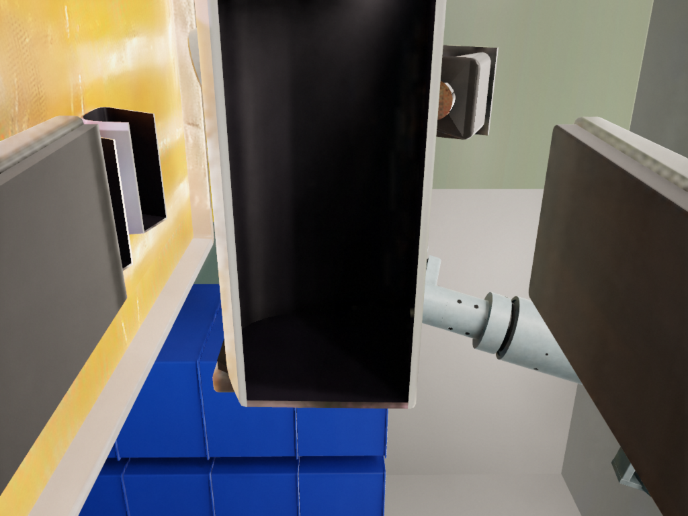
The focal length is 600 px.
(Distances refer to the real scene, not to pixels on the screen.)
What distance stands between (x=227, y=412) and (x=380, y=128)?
1.728 metres

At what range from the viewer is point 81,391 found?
1.068 ft

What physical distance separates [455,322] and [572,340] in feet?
1.921

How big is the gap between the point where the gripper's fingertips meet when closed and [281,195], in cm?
2.4

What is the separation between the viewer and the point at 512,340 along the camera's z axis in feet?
2.094

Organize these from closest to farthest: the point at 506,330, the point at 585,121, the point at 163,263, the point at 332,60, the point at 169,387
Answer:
the point at 585,121 < the point at 332,60 < the point at 163,263 < the point at 506,330 < the point at 169,387

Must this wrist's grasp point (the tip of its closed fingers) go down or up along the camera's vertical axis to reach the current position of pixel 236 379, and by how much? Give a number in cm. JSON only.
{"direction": "down", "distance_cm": 2.6}

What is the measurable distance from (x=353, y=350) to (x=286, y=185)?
1.31 inches

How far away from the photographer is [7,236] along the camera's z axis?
0.062m

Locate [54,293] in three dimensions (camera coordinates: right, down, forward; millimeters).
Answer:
(-34, 4, 72)

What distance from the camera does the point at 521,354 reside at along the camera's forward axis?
643mm

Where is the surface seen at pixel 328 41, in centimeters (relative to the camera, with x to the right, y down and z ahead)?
(-0.3, -3.7, 10.4)

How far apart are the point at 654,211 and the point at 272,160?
6.8 cm

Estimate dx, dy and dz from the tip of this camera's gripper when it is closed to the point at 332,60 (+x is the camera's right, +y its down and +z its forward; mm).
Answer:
(0, -28, 13)

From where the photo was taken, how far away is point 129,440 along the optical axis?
1775 mm

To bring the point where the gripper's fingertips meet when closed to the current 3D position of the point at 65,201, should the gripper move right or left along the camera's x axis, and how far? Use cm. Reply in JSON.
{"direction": "left", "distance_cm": 3.3}

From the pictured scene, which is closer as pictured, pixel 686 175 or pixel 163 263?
pixel 686 175

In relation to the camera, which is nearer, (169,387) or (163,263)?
(163,263)

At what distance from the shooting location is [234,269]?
88mm

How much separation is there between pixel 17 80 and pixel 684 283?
28.0cm

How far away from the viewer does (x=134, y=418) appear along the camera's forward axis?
5.724 ft

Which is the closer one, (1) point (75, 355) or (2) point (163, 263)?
(1) point (75, 355)

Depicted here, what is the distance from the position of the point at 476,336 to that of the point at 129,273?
0.396 meters

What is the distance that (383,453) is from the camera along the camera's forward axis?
5.932 ft

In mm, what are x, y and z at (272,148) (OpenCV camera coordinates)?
(-13, -20, 109)

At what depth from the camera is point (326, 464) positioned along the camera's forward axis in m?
1.872

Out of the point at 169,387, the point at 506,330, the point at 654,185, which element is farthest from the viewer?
the point at 169,387
